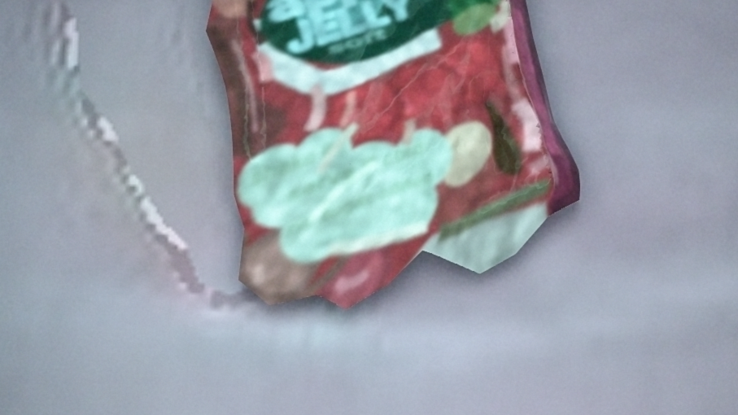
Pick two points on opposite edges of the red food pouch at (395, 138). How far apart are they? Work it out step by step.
Real span ≈ 9.2 cm
Edges: (233, 160), (553, 118)
Apparent span = √((553 − 233)² + (160 − 118)²) = 323 px
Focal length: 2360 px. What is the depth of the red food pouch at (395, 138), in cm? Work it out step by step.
Distance from the camera = focal length × real span ÷ apparent span = 2360 × 9.2 ÷ 323 = 67.2 cm
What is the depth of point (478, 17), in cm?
66.8
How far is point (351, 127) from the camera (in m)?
0.665
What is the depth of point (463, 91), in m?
0.664
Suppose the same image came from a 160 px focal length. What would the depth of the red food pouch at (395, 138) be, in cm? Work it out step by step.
Distance from the camera = focal length × real span ÷ apparent span = 160 × 9.2 ÷ 323 = 4.6 cm
